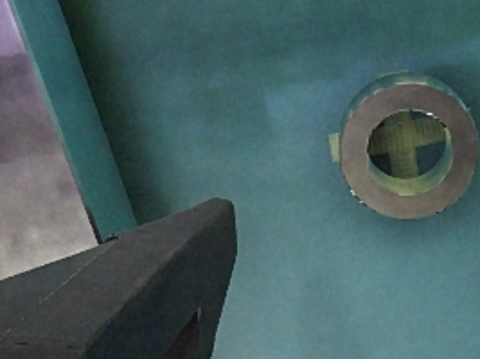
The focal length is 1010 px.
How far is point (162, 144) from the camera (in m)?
0.189
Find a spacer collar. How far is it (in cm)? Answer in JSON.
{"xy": [394, 201], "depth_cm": 18.3}
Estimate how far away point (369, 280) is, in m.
0.200
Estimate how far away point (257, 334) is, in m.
0.204
